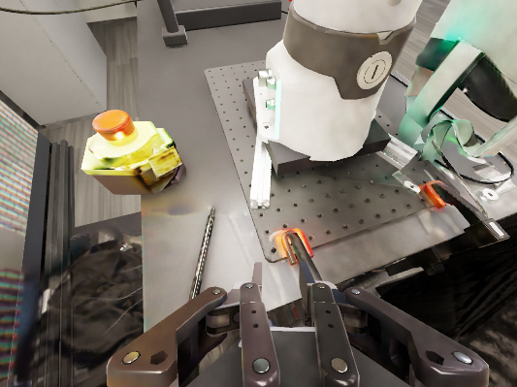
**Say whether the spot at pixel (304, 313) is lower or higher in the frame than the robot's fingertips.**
Lower

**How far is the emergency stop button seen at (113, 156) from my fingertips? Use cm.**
23.9 centimeters

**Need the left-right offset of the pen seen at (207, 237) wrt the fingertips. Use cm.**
8.8 centimeters to the left

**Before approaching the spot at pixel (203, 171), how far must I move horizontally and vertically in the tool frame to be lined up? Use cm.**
11.5 centimeters to the left; 8.9 centimeters up

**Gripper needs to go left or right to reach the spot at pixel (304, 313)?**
Right

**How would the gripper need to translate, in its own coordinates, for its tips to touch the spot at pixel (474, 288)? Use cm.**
21.2 centimeters to the right; 4.0 centimeters down; 5.1 centimeters forward

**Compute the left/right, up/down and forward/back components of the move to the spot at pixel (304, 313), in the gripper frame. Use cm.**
3.8 centimeters to the right; 10.1 centimeters down; 9.8 centimeters forward

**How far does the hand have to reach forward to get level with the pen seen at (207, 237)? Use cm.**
9.9 centimeters

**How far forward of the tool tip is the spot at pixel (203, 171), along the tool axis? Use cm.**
17.8 centimeters

